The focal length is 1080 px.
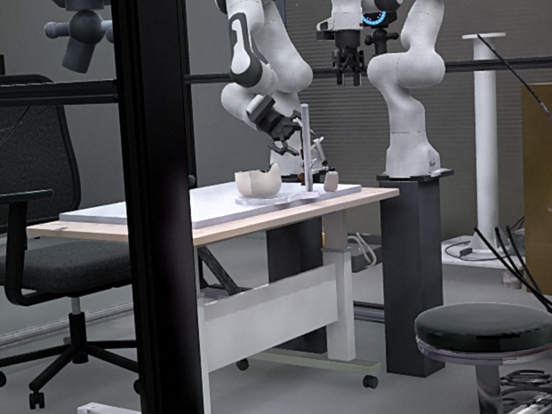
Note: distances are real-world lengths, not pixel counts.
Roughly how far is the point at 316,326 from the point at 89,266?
2.362 feet

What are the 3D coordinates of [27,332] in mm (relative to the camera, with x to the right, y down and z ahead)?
(-967, 489, 4178)

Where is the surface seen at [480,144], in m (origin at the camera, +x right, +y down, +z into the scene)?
(0.934, -0.286, 4.916)

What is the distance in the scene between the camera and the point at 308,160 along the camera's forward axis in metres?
3.046

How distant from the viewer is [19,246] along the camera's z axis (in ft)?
10.588

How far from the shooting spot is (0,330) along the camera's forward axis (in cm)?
440.1

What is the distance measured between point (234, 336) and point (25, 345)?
1.485 metres

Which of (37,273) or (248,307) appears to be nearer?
(248,307)

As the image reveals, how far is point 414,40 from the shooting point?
3359mm

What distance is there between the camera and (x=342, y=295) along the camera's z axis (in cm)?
331.9

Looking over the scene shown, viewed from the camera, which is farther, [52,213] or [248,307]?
[52,213]

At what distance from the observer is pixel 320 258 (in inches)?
147.01

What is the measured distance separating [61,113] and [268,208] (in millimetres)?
1183

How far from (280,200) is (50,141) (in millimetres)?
1168

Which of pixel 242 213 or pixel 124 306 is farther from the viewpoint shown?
pixel 124 306

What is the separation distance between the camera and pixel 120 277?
338.1 cm

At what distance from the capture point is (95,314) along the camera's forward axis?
14.441 feet
